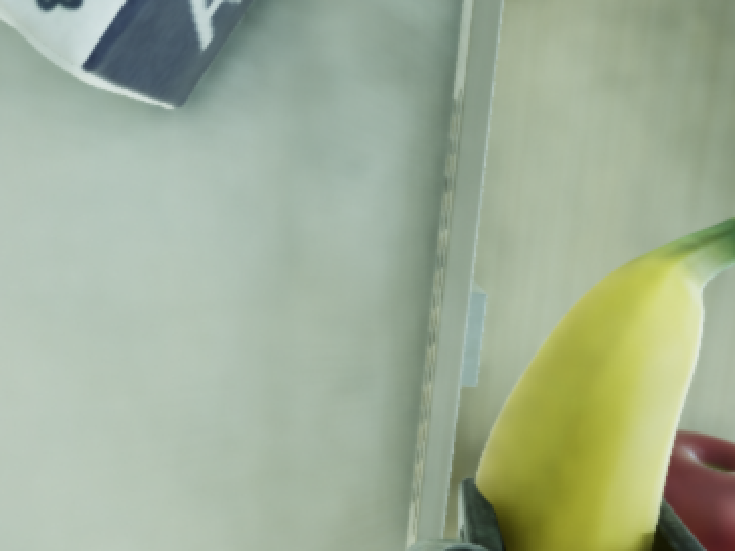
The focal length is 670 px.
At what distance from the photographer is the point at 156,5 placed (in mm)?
194

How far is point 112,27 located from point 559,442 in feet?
0.514

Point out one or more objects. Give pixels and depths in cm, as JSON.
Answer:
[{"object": "yellow banana", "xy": [598, 371], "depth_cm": 13.0}]

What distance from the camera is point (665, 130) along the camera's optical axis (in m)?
0.250

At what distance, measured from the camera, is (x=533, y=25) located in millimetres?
249

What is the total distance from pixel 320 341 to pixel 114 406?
0.300 ft

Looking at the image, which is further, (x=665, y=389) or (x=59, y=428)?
(x=59, y=428)

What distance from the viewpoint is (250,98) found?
26.2 cm

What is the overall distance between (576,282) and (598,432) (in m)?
0.137

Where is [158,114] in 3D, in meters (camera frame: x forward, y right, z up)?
(0.265, -0.081, 0.062)

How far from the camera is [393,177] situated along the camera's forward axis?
0.262m

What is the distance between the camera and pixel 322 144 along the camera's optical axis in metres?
0.263

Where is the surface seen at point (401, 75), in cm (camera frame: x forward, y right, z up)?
(25.9, 1.3, 7.6)

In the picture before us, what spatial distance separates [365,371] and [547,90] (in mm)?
129

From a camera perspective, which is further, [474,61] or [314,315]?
[314,315]

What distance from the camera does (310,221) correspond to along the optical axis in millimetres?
266

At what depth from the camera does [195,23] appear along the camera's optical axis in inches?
8.72

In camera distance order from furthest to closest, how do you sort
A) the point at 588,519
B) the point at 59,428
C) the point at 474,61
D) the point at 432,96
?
the point at 59,428 > the point at 432,96 > the point at 474,61 > the point at 588,519
